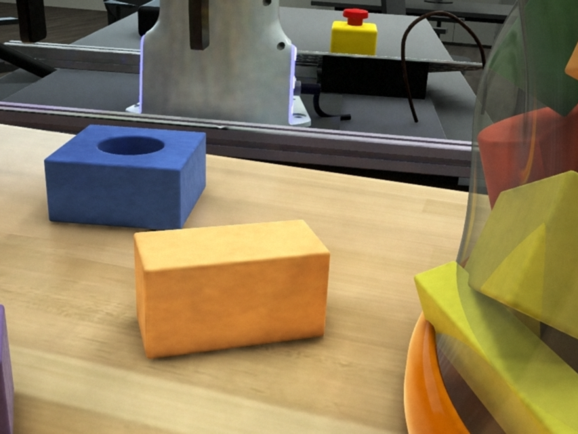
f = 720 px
[request] Range to the orange block at (271, 294)?
1. 20 centimetres
2. 29 centimetres
[reply] 2
[request] Range to the blue block at (139, 175)?
1. 39 centimetres
2. 19 centimetres
[reply] 1
[request] Range to the spot at pixel (186, 285)?
1. 28 centimetres
2. 18 centimetres
3. 12 centimetres
[reply] 1
[request] Range to the spot at pixel (369, 206)?
1. 45 centimetres
2. 21 centimetres
3. 10 centimetres
[reply] 1
[request] Range to the spot at pixel (7, 277)?
1. 35 centimetres
2. 16 centimetres
3. 7 centimetres
[reply] 1
